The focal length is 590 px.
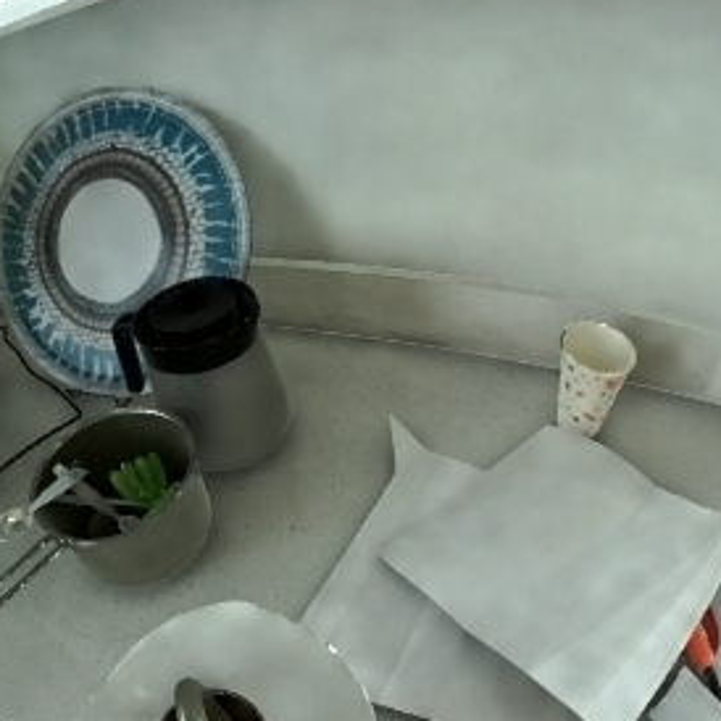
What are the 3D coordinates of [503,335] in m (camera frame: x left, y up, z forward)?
(-0.184, 0.036, 0.744)

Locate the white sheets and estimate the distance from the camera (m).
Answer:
[456, 632], 0.461 m

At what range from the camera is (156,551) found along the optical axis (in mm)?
487

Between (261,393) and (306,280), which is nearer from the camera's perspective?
(261,393)

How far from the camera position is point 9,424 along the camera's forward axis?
28.63 inches

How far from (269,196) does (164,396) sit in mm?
309

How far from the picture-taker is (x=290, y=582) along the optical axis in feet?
1.72

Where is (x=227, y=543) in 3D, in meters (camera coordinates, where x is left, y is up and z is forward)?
(0.133, -0.185, 0.561)

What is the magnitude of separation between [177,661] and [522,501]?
0.44m

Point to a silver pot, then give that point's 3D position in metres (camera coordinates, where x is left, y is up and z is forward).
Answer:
(124, 435), at (0.253, -0.077, 0.592)

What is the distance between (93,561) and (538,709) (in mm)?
419

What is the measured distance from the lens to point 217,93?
0.66m

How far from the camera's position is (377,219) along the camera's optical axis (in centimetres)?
72.2

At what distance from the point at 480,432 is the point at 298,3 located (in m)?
0.52

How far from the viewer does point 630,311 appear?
66.9 centimetres

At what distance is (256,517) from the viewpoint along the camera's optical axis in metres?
0.59

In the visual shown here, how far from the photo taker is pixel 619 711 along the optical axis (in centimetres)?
35.4

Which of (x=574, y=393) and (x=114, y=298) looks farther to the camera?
(x=114, y=298)
